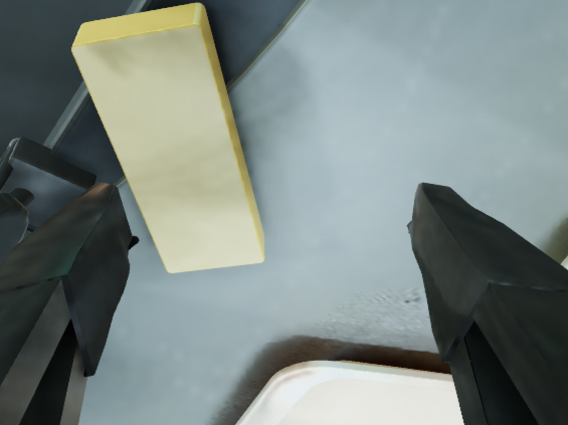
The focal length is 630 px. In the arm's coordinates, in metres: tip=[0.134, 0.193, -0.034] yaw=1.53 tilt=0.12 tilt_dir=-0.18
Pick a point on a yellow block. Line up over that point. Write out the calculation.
Yellow block: pixel (213, 226)
Where the gripper would land: (268, 98)
Error right in the image ≈ -0.014 m
Error up in the image ≈ -0.035 m
Image right, in the arm's axes = (cos(yaw), sin(yaw)) = (cos(1.53), sin(1.53)) = (0.041, 0.999)
Image up, in the arm's axes = (-sin(yaw), cos(yaw)) = (-0.999, 0.041)
Move = error right * image right + error up * image up = -0.014 * (0.041, 0.999) + (-0.035) * (-0.999, 0.041) = (0.034, -0.015) m
New position = tip + move = (0.134, 0.193) + (0.034, -0.015) = (0.168, 0.178) m
Length of the move = sqrt(0.034^2 + (-0.015)^2) = 0.037 m
Lined up before moving (within 0.02 m)? 0.037 >= 0.02, so no
